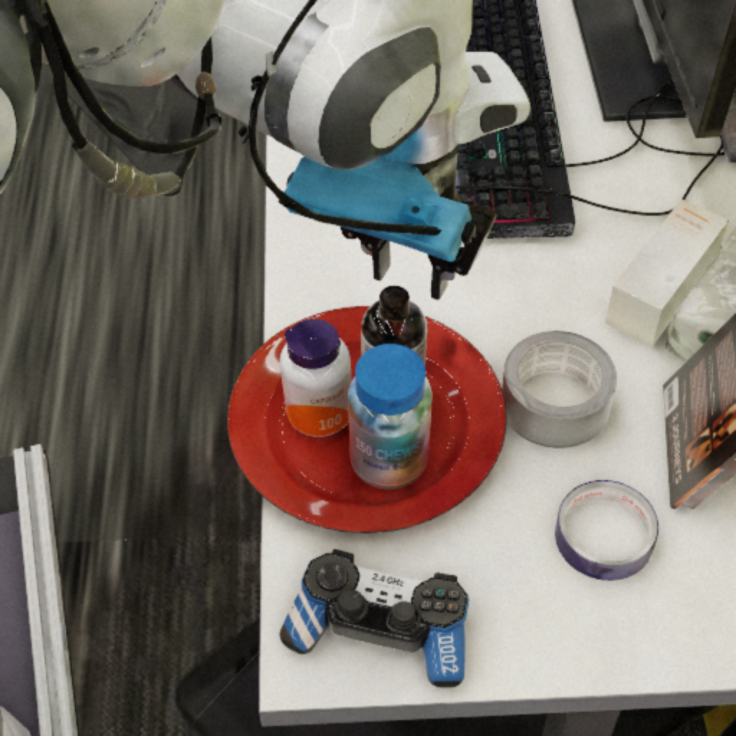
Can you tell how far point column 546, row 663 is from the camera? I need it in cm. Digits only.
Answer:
104.1
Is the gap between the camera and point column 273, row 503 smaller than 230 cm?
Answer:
Yes.
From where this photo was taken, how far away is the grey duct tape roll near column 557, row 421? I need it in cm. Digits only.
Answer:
113.9
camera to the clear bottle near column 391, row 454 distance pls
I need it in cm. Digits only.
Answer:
109.4
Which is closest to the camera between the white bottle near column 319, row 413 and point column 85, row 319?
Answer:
white bottle near column 319, row 413
